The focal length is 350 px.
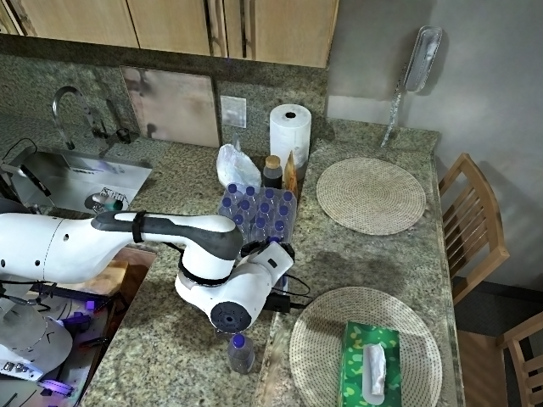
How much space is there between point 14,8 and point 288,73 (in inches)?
34.48

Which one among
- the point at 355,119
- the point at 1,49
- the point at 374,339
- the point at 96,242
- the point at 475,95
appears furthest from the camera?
the point at 1,49

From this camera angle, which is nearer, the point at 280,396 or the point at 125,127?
the point at 280,396

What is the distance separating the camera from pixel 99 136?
1.59 m

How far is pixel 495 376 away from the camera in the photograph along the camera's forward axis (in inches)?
45.94

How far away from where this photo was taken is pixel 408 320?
0.97 metres

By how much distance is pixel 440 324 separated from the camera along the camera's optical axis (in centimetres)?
97.2

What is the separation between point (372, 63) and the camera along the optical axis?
1.25m

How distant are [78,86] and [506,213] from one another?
2029mm

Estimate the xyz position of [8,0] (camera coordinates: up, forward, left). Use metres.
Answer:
(0.572, 0.998, 0.742)

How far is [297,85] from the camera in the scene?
1358mm

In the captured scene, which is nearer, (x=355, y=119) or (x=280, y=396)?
(x=280, y=396)

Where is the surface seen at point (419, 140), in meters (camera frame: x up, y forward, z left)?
(0.253, 1.417, -0.592)

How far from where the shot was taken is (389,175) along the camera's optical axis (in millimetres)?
1359

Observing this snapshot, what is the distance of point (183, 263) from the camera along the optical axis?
2.147 feet

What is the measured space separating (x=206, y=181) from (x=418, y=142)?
2.907 feet

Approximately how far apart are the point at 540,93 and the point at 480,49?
0.28 m

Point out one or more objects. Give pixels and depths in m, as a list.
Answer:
- white plastic bag (228, 159): 1.388 m
- cutting board (189, 117): 1.558 m
- round woven placemat (366, 191): 1.303 m
- wooden chair (498, 258): 1.027 m
